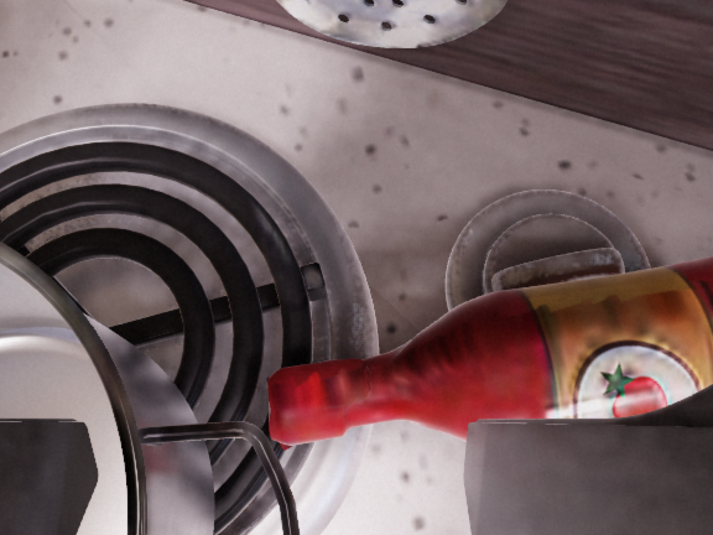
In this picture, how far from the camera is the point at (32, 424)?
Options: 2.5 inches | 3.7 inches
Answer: 3.7 inches
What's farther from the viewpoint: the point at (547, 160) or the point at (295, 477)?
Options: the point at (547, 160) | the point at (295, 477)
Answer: the point at (547, 160)
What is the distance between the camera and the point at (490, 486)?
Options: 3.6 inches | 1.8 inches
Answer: 3.6 inches
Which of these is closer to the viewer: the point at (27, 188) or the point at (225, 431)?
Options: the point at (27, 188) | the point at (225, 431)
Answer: the point at (225, 431)
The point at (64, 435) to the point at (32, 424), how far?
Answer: 0.4 inches
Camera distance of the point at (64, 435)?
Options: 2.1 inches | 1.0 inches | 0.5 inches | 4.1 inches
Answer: 4.1 inches
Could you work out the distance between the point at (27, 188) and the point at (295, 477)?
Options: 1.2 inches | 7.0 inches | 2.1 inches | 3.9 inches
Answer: 3.9 inches
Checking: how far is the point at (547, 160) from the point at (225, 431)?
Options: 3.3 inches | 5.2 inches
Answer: 5.2 inches
